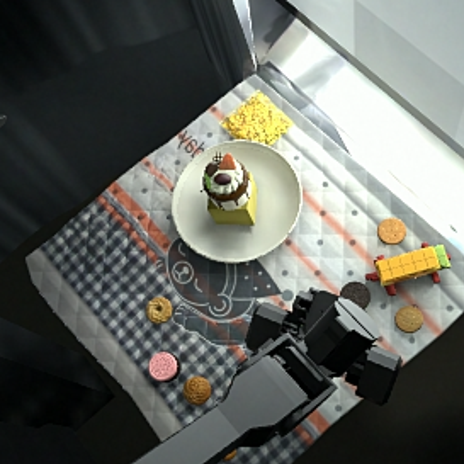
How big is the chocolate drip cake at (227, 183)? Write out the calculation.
Actual span ≈ 7.5 cm
Opposite edges: (207, 165), (246, 200)
Span in pixels = √((246 - 207)² + (200 - 165)²) = 52 px
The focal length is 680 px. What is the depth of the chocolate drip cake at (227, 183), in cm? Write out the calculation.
Depth = focal length · actual span / span in pixels = 680 · 7.5 / 52 = 98.1 cm
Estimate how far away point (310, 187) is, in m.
1.020
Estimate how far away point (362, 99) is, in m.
1.084
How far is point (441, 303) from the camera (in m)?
0.931
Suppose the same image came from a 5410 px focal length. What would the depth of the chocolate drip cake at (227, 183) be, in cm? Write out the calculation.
Depth = focal length · actual span / span in pixels = 5410 · 7.5 / 52 = 780.3 cm
